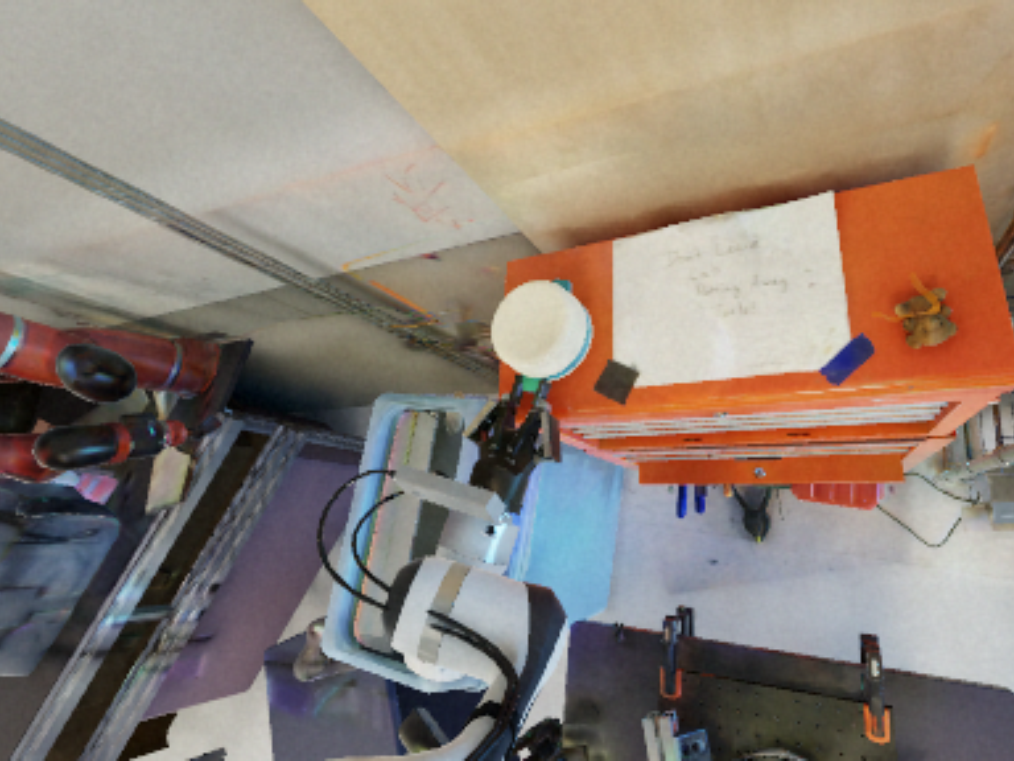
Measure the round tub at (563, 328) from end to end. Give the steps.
True span ≈ 13.1 cm
Edge pixels: (516, 288), (567, 374)
Span in the image = √((567 - 516)² + (374 - 288)²) = 100 px
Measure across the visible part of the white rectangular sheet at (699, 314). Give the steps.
True span ≈ 28.0 cm
Edge pixels: (613, 332), (844, 286)
Span in the image = √((844 - 613)² + (332 - 286)²) = 236 px
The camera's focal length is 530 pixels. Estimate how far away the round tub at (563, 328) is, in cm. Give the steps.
Distance from the camera = focal length × true span / span in the image = 530 × 13.1 / 100 = 69.4 cm
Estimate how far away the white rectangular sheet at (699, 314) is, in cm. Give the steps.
Distance from the camera = focal length × true span / span in the image = 530 × 28.0 / 236 = 62.9 cm
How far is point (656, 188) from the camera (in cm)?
74.9
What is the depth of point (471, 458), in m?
0.901
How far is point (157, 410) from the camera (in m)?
1.514
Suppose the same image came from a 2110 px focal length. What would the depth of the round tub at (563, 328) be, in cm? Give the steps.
Distance from the camera = focal length × true span / span in the image = 2110 × 13.1 / 100 = 276.4 cm
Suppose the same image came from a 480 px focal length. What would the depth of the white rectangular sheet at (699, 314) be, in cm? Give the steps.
Distance from the camera = focal length × true span / span in the image = 480 × 28.0 / 236 = 56.9 cm
